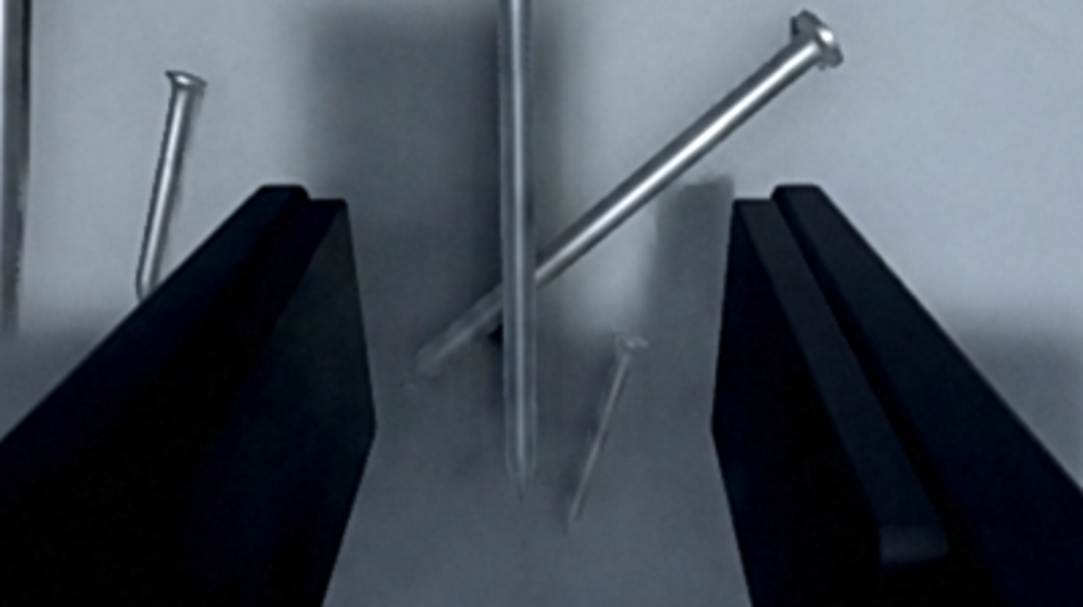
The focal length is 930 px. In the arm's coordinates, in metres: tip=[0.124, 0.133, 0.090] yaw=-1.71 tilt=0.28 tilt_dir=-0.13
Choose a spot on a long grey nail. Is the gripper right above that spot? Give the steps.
Long grey nail: pixel (523, 276)
Spot straight below the gripper: (548, 279)
Offset right in the image ≈ -0.002 m
Offset up in the image ≈ 0.001 m
Image right, in the arm's axes = (cos(yaw), sin(yaw)) = (cos(-1.71), sin(-1.71)) = (-0.139, -0.990)
Image up, in the arm's axes = (-sin(yaw), cos(yaw)) = (0.990, -0.139)
Move = offset right × image right + offset up × image up = -0.002 × (-0.139, -0.990) + 0.001 × (0.990, -0.139) = (0.001, 0.002) m
Target = tip + move = (0.124, 0.133) + (0.001, 0.002) = (0.125, 0.135) m
Length of the move = √(0.001² + 0.002²) = 0.002 m
Lined up (within 0.02 m)? 0.002 < 0.02, so yes
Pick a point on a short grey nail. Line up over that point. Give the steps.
Short grey nail: pixel (167, 167)
Spot straight below the gripper: (548, 279)
Offset right in the image ≈ -0.039 m
Offset up in the image ≈ 0.012 m
Image right, in the arm's axes = (cos(yaw), sin(yaw)) = (cos(-1.71), sin(-1.71)) = (-0.139, -0.990)
Image up, in the arm's axes = (-sin(yaw), cos(yaw)) = (0.990, -0.139)
Move = offset right × image right + offset up × image up = -0.039 × (-0.139, -0.990) + 0.012 × (0.990, -0.139) = (0.017, 0.037) m
Target = tip + move = (0.124, 0.133) + (0.017, 0.037) = (0.141, 0.170) m
Length of the move = √(0.017² + 0.037²) = 0.041 m
Lined up to begin with (within 0.02 m)? 0.041 ≥ 0.02, so no
